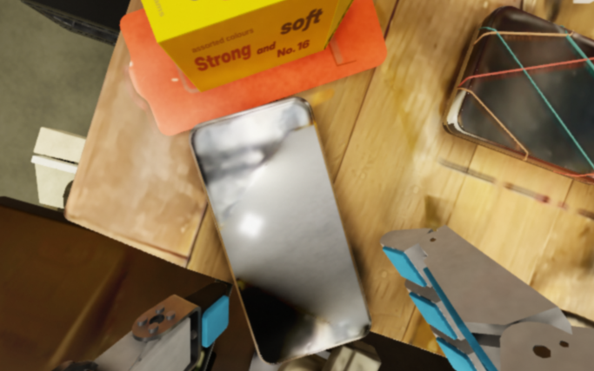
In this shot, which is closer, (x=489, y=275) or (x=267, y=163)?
(x=489, y=275)

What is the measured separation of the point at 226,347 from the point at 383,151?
37.6 cm

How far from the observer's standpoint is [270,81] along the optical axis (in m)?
0.127

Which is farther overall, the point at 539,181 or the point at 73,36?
the point at 73,36

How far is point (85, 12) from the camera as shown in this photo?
454mm

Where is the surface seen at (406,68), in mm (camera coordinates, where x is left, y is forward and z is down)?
(-72, 133, -78)

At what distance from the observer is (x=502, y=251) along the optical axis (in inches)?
5.88

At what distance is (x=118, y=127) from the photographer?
12.7 centimetres

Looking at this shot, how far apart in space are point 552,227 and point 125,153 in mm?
298

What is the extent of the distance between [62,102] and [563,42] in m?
1.327

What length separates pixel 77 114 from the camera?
80.7cm

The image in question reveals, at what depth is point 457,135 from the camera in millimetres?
134

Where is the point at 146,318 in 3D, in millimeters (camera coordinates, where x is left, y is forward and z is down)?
(71, 97, 62)

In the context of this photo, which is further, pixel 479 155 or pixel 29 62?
pixel 29 62

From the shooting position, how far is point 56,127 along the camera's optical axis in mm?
807

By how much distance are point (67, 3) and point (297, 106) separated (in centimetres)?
73.3

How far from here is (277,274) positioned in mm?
131

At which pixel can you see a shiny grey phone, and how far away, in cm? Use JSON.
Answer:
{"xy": [283, 192], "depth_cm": 12.6}
